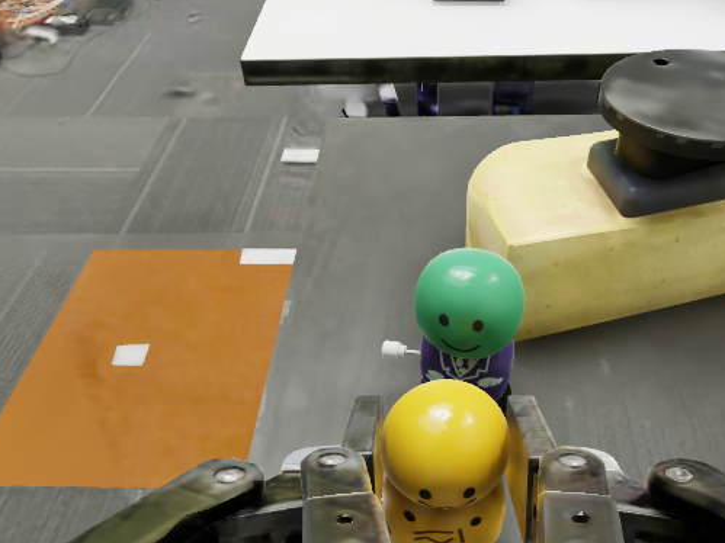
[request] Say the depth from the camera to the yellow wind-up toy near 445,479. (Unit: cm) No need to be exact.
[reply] 15 cm
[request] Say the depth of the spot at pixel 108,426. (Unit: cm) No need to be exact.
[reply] 121 cm
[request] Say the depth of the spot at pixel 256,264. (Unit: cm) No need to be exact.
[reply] 153 cm
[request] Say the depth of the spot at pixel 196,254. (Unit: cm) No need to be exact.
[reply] 157 cm
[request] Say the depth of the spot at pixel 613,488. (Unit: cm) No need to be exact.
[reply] 13 cm
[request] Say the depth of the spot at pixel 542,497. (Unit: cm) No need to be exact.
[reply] 10 cm
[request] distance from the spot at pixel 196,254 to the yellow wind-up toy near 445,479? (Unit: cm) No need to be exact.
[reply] 147 cm
